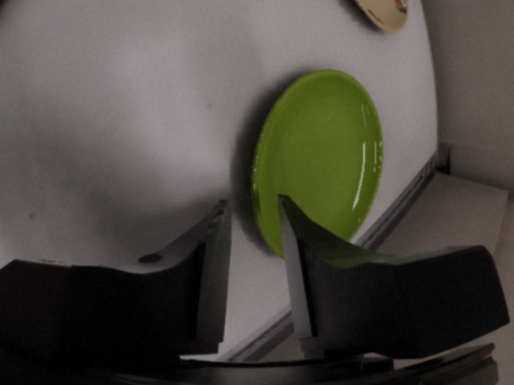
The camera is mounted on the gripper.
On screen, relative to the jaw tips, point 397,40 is higher.
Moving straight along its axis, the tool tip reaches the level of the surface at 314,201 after 3 centimeters.
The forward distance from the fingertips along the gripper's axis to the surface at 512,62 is 21 centimeters.
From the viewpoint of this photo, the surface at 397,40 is 24 centimeters away.
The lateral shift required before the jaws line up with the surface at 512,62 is 40 centimeters right.
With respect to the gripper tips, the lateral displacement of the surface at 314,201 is 5 centimeters right.
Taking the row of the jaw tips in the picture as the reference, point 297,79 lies above it.
